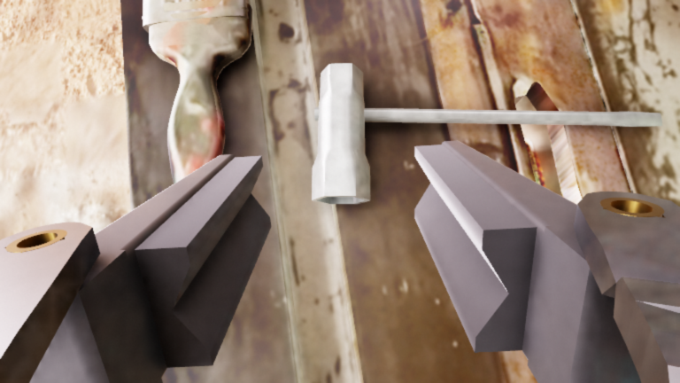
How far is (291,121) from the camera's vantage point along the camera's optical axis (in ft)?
0.622

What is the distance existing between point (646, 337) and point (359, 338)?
0.484 ft

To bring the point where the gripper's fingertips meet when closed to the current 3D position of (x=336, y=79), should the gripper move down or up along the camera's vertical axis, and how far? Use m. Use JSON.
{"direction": "up", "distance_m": 0.048}

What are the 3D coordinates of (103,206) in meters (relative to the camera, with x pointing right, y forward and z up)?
(-0.715, 1.141, -0.044)

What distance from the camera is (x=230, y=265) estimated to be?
0.079 m

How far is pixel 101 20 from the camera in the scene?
1.263 meters

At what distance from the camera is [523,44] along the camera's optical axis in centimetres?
18.7

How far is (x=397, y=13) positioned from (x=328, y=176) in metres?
0.098

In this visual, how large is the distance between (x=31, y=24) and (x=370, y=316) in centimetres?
164.4

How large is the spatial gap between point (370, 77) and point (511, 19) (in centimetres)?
7.7

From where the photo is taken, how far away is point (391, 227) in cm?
17.2

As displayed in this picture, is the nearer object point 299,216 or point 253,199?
point 253,199

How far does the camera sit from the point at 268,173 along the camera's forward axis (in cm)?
17.8

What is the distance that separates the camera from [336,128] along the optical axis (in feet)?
0.527

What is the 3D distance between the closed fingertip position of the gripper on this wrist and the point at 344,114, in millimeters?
62

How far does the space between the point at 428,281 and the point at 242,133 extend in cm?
11.1

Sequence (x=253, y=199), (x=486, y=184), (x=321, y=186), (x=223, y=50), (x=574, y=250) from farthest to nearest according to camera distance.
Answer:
(x=223, y=50), (x=321, y=186), (x=253, y=199), (x=486, y=184), (x=574, y=250)

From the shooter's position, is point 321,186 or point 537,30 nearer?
point 321,186

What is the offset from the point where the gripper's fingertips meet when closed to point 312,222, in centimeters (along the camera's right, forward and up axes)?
(-1.3, 7.1, -1.6)

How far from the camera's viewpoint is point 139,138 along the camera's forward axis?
183 millimetres

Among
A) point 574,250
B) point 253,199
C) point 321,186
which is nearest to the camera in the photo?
point 574,250

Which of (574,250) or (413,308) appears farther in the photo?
(413,308)

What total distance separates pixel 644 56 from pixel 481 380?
0.172 meters

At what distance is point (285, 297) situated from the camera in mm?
167

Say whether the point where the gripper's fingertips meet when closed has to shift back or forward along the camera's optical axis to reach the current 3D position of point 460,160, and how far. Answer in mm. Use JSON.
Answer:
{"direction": "back", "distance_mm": 21}

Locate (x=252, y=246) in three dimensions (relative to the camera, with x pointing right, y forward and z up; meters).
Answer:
(-0.021, 0.092, -0.013)

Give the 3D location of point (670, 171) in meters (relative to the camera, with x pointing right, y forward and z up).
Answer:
(0.151, 0.173, 0.009)
